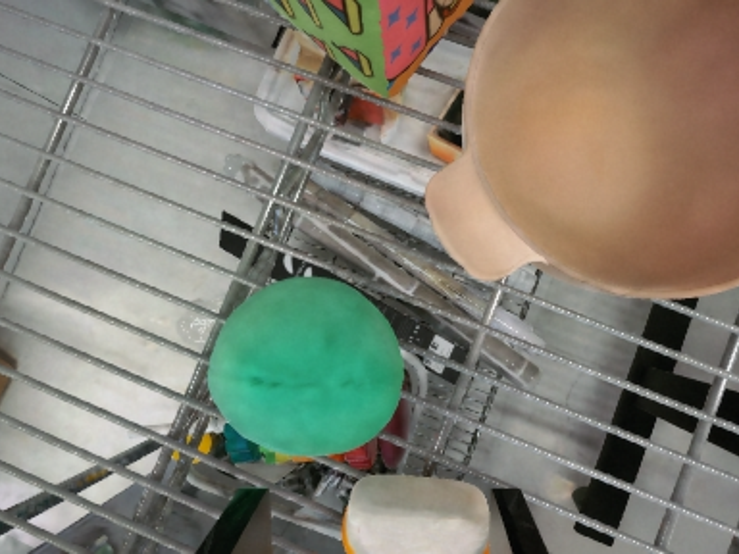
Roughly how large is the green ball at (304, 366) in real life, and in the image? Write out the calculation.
True size ≈ 6.5 cm
Opposite edges: (207, 366), (403, 366)
Size in pixels = 403 - 207 = 196 px
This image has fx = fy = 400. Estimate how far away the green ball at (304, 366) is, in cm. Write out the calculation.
Depth = focal length * true size / size in pixels = 400 * 6.5 / 196 = 13.3 cm
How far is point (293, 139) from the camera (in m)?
0.187
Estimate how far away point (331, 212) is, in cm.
72.5
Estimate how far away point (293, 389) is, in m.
0.120
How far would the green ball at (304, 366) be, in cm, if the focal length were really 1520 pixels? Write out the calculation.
Depth = focal length * true size / size in pixels = 1520 * 6.5 / 196 = 50.4 cm
